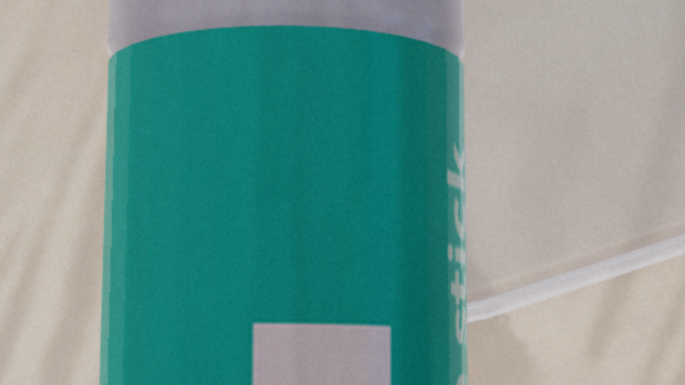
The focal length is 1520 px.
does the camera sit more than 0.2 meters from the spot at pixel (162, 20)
no
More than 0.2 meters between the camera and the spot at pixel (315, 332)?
no
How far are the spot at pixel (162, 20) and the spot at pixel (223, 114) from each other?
0.008 meters
